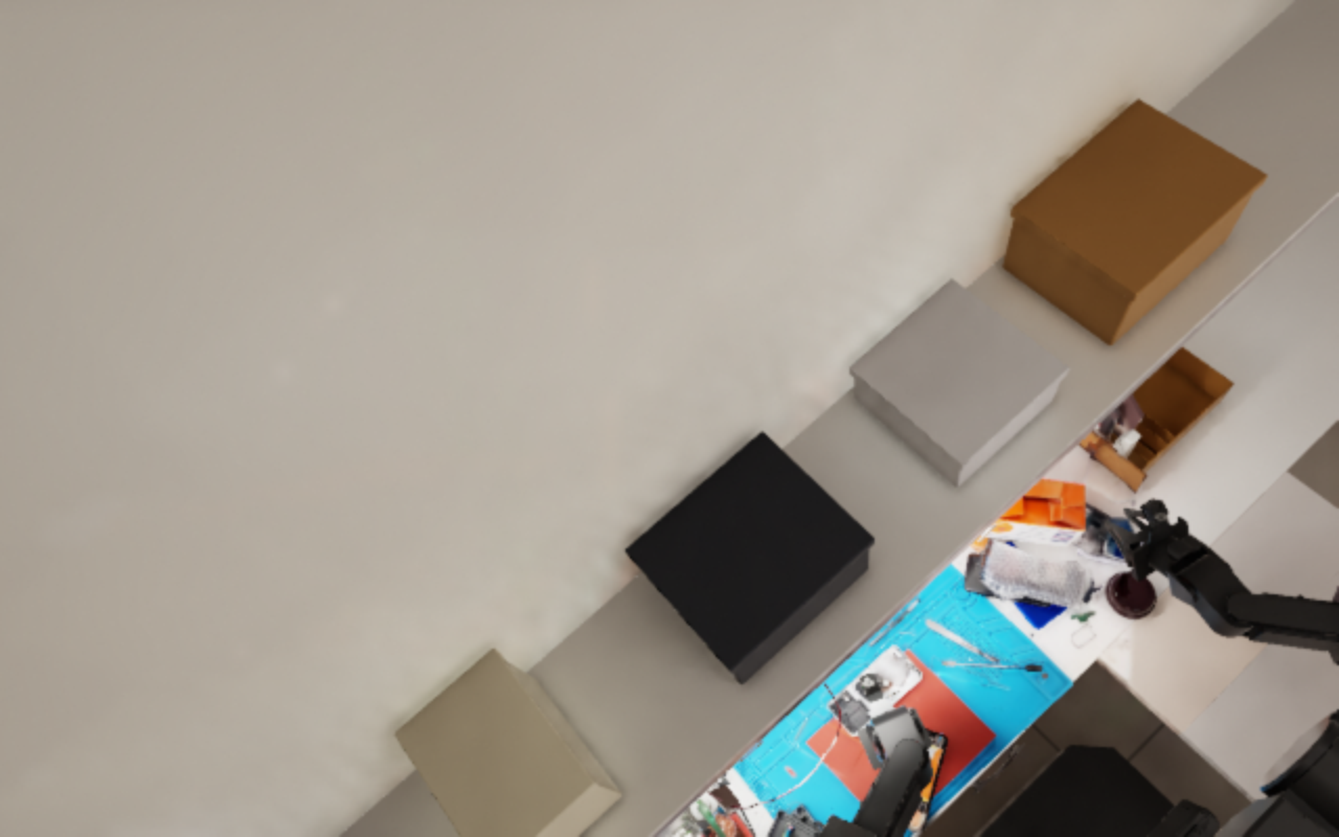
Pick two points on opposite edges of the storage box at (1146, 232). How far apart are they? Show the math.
Actual size ~ 24.4 cm
Opposite edges: (1073, 153), (1186, 276)
Apparent size = sqrt((1186 - 1073)**2 + (276 - 153)**2) = 167 px
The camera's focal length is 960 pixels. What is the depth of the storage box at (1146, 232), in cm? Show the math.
Depth = focal length * actual size / apparent size = 960 * 24.4 / 167 = 140.3 cm
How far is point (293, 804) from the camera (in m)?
1.154
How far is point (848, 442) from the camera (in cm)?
142.5
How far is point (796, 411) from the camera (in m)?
1.377
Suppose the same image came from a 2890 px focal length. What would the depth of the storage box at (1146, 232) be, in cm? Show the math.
Depth = focal length * actual size / apparent size = 2890 * 24.4 / 167 = 422.3 cm
